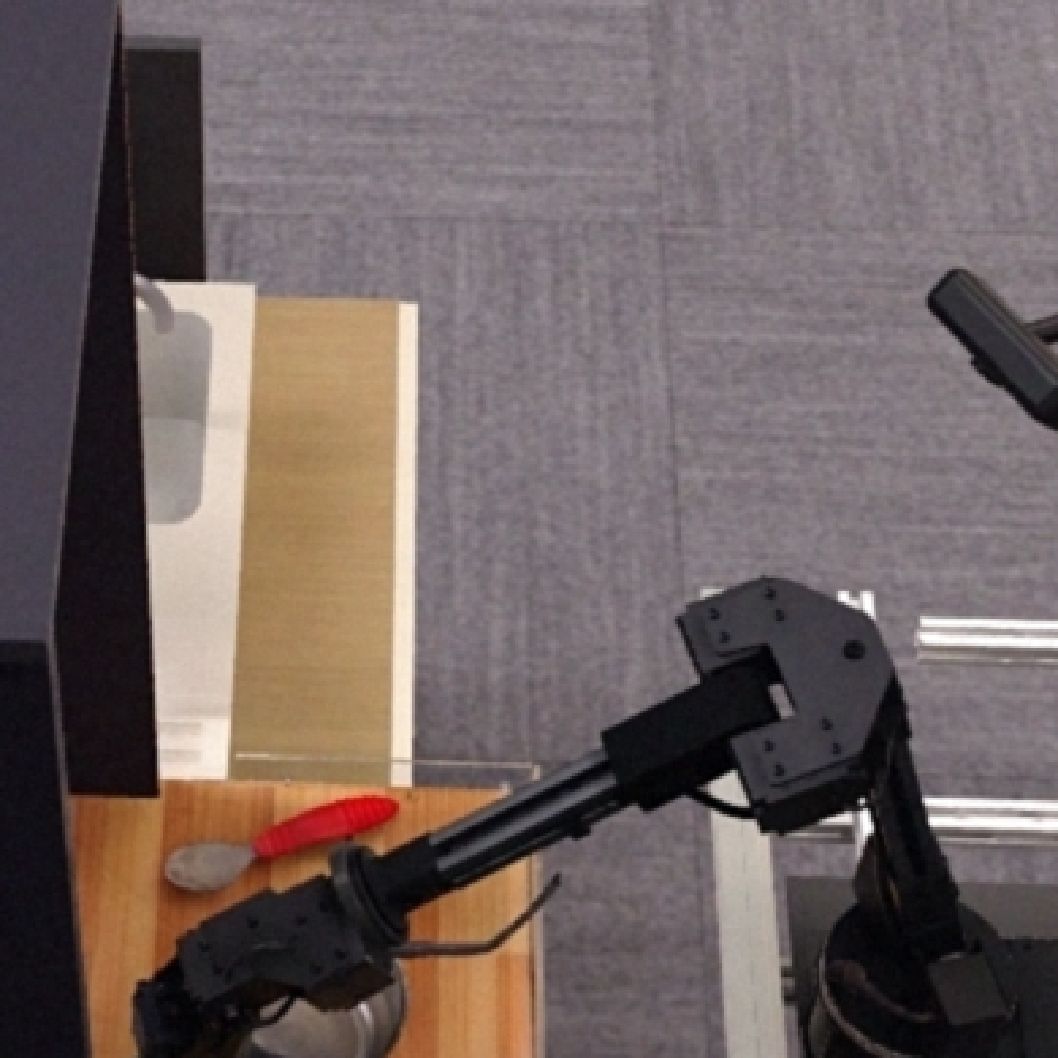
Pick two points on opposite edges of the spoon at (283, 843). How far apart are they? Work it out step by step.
Real size ~ 13.0 cm
Opposite edges: (168, 877), (398, 810)
Size in pixels = sqrt((398 - 168)**2 + (877 - 810)**2) = 240 px
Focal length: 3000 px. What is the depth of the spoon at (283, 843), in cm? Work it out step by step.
Depth = focal length * real size / size in pixels = 3000 * 13.0 / 240 = 162.5 cm
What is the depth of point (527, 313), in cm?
265.2
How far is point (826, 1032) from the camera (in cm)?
146.8
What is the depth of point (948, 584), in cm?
245.4
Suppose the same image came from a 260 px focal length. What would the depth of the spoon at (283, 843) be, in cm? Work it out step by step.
Depth = focal length * real size / size in pixels = 260 * 13.0 / 240 = 14.1 cm
